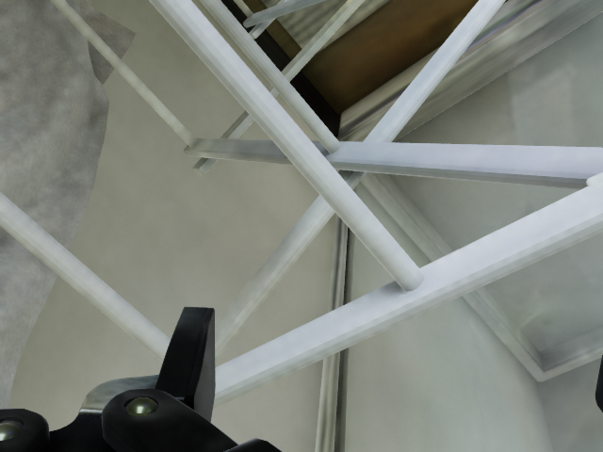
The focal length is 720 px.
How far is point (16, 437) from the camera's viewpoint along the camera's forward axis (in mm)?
100

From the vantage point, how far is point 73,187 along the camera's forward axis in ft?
1.858

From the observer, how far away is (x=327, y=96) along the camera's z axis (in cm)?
137.6

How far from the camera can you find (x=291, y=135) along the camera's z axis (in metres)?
0.238

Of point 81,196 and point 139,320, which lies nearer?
point 139,320

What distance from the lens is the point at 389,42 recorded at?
130.2 centimetres

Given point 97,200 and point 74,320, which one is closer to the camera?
point 74,320

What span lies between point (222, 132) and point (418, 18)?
48.1cm

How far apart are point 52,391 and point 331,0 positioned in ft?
2.962

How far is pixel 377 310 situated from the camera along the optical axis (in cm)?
27.6

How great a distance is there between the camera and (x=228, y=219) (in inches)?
35.23

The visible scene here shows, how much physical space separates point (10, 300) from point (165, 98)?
1.601 ft

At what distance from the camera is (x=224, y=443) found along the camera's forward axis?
0.101 meters

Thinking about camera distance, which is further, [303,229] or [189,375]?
[303,229]

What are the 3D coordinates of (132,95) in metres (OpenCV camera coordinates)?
(-0.202, -0.156, 0.858)

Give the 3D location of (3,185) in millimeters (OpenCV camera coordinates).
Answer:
(-209, -28, 505)

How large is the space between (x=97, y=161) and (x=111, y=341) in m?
0.159
